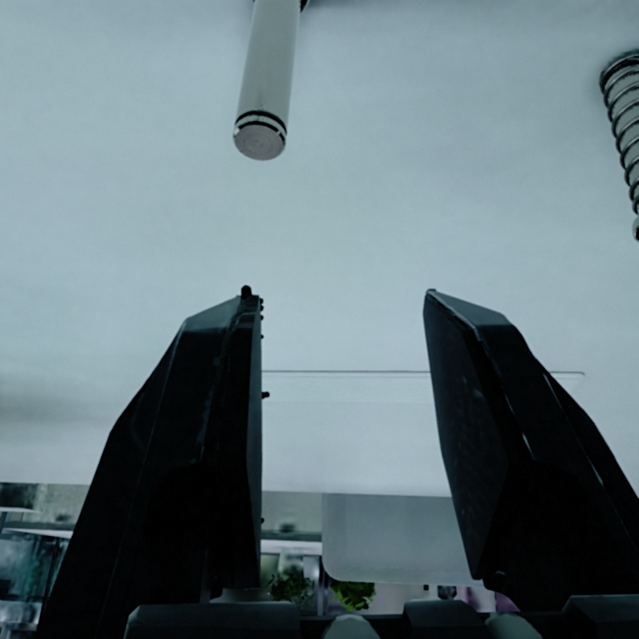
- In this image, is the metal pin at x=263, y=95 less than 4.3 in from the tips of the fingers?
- yes
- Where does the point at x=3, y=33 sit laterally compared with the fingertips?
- left by 3.8 in
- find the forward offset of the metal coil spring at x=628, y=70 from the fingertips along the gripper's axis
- 2.9 in
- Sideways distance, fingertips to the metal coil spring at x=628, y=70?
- right by 3.5 in
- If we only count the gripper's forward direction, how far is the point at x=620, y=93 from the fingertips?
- 2.7 in
